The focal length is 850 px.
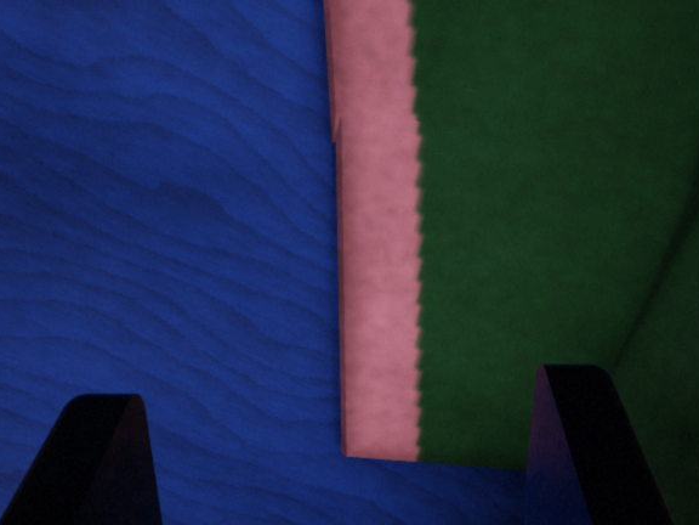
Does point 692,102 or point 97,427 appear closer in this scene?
point 97,427

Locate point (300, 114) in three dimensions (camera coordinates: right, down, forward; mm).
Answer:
(-9, -26, 153)

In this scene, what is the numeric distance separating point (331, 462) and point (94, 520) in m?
0.124

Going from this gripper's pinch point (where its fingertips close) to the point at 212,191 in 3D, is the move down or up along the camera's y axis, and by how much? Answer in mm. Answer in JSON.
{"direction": "up", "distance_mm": 32}

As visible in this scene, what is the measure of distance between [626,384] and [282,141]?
0.264 feet

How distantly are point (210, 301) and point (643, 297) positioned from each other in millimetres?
84

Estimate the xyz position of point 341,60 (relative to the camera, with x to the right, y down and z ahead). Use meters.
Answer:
(-0.001, -0.034, 0.144)

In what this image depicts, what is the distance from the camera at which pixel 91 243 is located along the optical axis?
0.166 meters

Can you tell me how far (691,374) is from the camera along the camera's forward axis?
5.87 inches

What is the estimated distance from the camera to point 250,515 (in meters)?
0.195

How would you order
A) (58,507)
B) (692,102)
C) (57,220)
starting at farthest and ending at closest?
(57,220) > (692,102) > (58,507)

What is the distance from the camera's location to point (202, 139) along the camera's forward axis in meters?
0.156

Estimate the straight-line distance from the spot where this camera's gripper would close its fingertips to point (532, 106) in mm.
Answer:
83

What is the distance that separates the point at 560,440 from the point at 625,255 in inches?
3.81

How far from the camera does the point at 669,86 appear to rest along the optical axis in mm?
143

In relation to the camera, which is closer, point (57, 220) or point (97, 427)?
point (97, 427)

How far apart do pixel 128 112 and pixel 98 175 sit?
1.4cm

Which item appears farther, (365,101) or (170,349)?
(170,349)

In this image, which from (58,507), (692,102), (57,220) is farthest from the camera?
(57,220)

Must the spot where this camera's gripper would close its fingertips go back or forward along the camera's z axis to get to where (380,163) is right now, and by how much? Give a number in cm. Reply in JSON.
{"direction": "forward", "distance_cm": 6.8}

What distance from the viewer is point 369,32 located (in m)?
0.142

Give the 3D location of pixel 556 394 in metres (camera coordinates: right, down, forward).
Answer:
(0.017, 0.011, 0.071)

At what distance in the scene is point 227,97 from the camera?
0.152 metres

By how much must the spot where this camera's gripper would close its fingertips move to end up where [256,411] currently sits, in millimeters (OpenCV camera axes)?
(-19, 13, 98)

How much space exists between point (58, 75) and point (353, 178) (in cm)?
5.5

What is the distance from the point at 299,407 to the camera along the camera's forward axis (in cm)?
18.1

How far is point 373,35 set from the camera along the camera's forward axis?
14.2 cm
